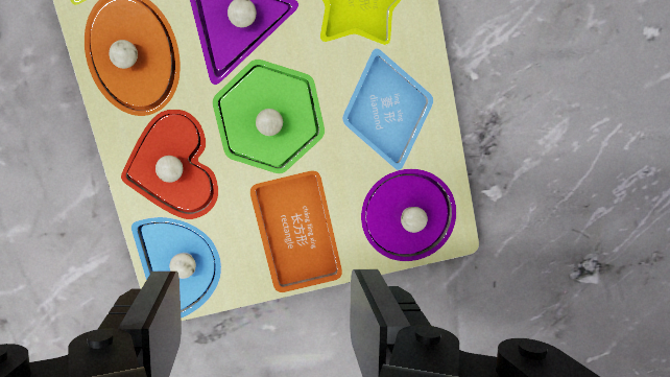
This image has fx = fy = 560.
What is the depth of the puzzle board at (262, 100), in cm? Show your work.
Physical size ≈ 17.9 cm
Endpoints: (95, 139), (447, 58)
Apparent size = √((447 − 95)² + (139 − 58)²) = 361 px
Distance = focal length × physical size ÷ apparent size = 560 × 17.9 ÷ 361 = 27.8 cm
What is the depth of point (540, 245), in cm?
30.3
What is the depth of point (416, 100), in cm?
28.4
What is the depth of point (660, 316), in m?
0.31
